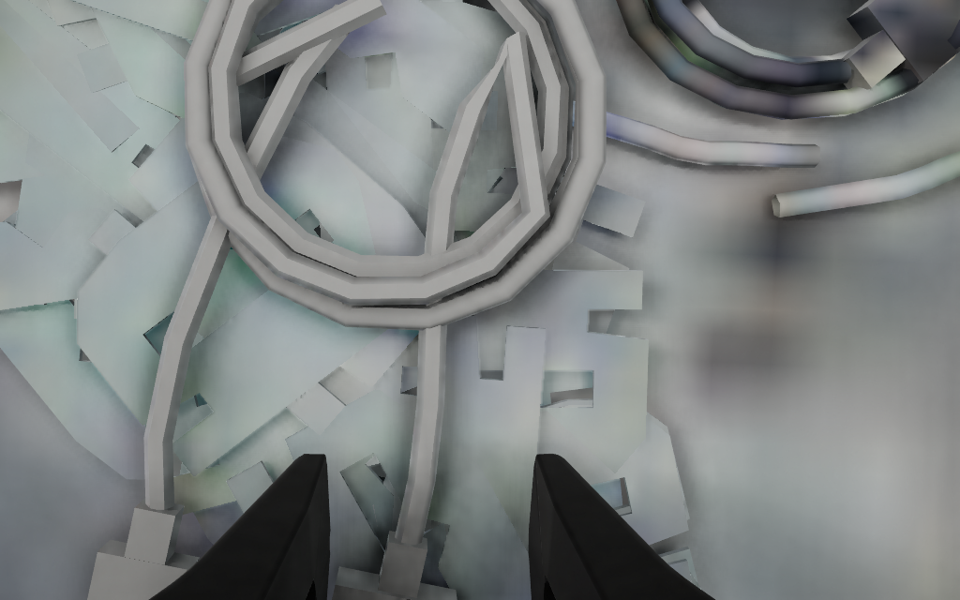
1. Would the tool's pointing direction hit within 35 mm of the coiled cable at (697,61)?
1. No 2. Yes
1. No
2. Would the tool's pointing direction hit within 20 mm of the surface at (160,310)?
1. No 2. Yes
1. No
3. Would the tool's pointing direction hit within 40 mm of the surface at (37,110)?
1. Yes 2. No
2. No
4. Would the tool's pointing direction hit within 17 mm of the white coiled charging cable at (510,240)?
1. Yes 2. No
2. No
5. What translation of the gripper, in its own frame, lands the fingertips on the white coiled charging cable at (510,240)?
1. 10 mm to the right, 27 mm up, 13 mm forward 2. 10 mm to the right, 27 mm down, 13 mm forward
1. 10 mm to the right, 27 mm up, 13 mm forward
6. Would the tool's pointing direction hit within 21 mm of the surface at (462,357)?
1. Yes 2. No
1. Yes
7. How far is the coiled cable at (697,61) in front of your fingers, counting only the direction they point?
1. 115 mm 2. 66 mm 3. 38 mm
3. 38 mm
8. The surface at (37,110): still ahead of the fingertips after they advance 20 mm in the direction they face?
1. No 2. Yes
2. Yes
